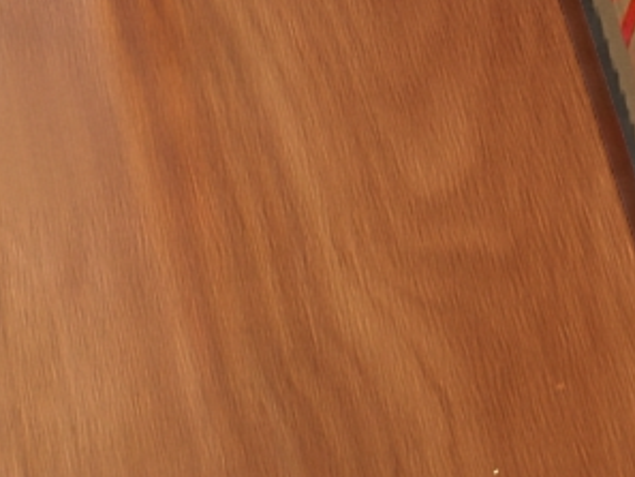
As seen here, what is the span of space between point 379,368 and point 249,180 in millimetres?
59

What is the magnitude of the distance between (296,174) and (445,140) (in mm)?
34

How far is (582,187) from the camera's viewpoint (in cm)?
68.3

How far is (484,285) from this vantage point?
0.67 meters

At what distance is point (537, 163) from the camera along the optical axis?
0.69m

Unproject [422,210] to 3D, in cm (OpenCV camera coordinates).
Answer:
(2.3, -0.6, 68.3)

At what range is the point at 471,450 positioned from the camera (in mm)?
644

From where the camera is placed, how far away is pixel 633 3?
71.6cm

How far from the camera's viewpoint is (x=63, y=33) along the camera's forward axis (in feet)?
2.37

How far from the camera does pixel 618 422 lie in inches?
25.43

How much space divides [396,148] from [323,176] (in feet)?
0.06

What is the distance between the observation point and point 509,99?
2.295 feet

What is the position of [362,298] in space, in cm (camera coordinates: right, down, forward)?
(1.0, 1.3, 67.0)

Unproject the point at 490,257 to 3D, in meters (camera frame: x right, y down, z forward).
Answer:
(0.037, 0.004, 0.674)

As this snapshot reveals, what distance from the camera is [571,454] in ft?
2.11

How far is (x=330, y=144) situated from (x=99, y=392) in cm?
8.1
